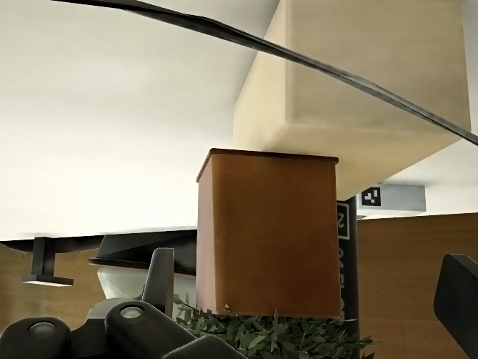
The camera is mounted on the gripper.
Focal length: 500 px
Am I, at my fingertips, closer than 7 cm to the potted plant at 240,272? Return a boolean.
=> True
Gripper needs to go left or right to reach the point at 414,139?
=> Right.
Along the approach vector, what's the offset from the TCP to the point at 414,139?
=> 4.7 cm.
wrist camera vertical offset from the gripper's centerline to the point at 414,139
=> Up by 3.2 cm.
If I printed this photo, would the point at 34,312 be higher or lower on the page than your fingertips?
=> Lower.
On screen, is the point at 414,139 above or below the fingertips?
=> Above.
